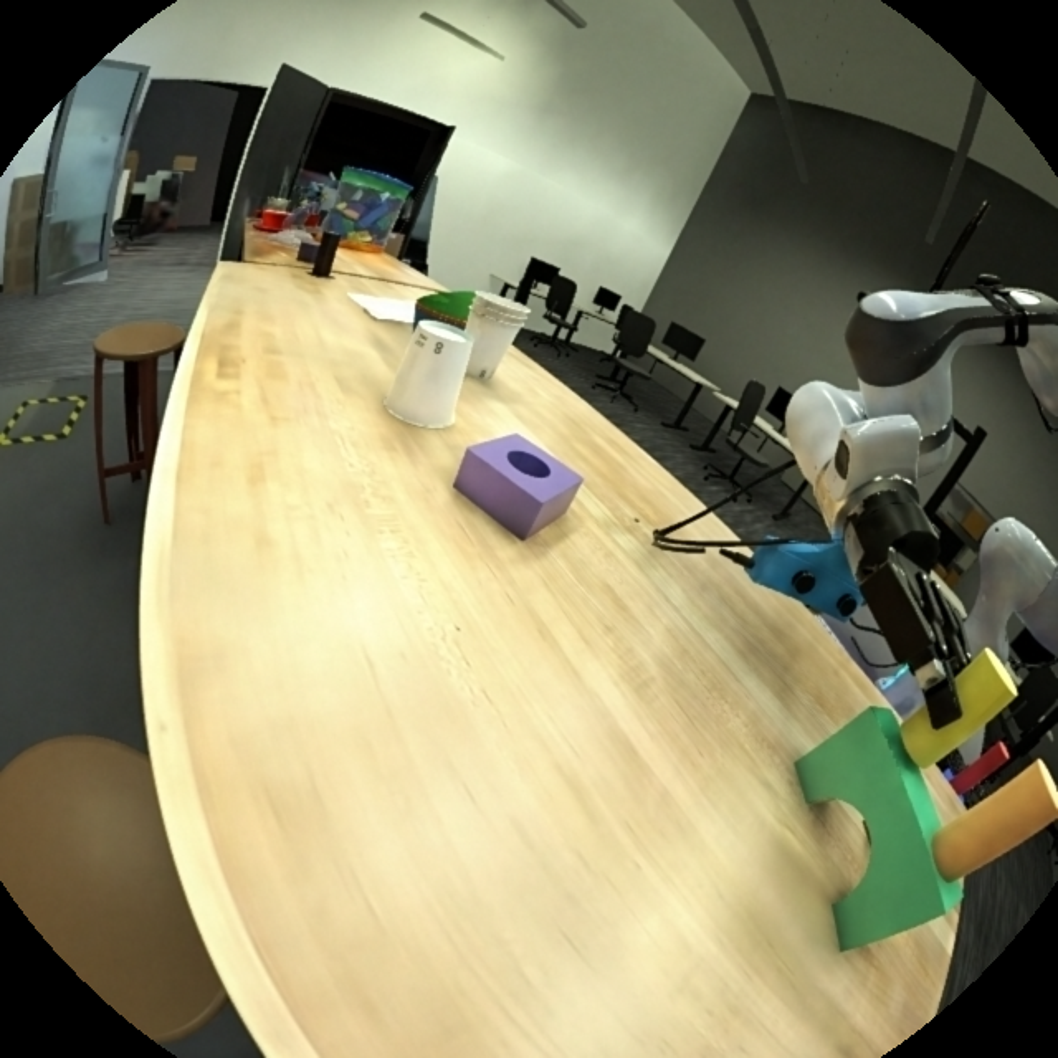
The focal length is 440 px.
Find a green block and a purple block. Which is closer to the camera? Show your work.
Green block: pixel (888, 774), depth ≈ 17.1 cm
Purple block: pixel (531, 483), depth ≈ 32.3 cm
Depths: 17.1 < 32.3
Answer: green block
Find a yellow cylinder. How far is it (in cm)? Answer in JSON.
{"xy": [977, 690], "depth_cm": 13.9}
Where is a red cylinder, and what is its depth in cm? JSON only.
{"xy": [953, 782], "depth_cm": 38.0}
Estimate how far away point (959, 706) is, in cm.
14.7
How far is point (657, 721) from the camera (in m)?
0.24
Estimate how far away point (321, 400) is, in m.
0.37
